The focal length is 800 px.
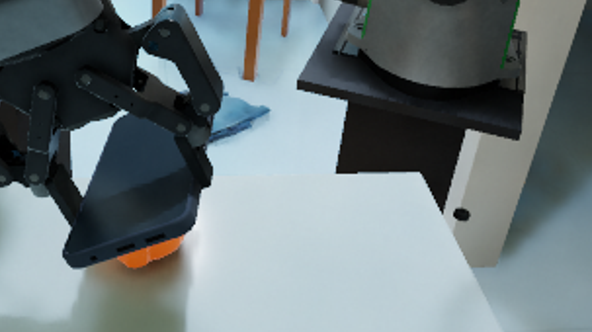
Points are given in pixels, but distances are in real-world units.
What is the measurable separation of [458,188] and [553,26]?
435 millimetres

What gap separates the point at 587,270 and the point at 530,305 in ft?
0.749

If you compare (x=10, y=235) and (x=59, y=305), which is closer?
(x=59, y=305)

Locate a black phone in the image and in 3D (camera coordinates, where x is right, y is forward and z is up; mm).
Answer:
(127, 204), at (-98, 466, -22)

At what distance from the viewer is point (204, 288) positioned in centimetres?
56.3

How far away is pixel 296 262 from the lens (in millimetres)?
595

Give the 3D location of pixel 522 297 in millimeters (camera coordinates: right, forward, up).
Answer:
(530, 1882, -309)

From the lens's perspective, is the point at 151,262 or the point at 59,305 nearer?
the point at 59,305

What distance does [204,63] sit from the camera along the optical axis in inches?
16.97

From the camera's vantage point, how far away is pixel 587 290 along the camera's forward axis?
1931 mm

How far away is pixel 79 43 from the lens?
0.419m

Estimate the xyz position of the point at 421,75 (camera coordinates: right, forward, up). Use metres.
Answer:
(0.124, 0.795, 0.090)

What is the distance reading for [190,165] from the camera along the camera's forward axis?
457 millimetres

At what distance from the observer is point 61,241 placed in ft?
1.920

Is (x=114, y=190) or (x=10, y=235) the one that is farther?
(x=10, y=235)

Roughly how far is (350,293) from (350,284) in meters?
0.010

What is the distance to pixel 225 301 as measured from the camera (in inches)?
21.81

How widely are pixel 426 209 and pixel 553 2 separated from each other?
1.030m
